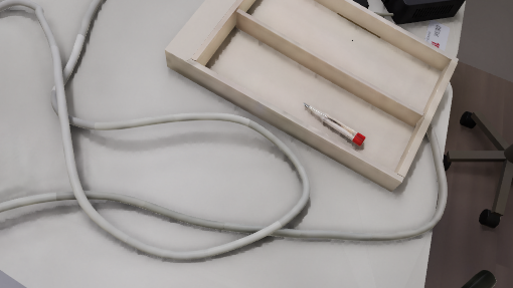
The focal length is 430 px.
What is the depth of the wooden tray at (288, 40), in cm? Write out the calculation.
Real size ≈ 28.0 cm
Edges: (204, 2), (428, 128)
Size in pixels = √((428 - 204)² + (128 - 2)²) = 257 px
Distance from the camera = focal length · real size / size in pixels = 430 · 28.0 / 257 = 46.8 cm
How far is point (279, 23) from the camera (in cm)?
50.8
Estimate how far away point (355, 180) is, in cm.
45.9
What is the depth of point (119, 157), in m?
0.410
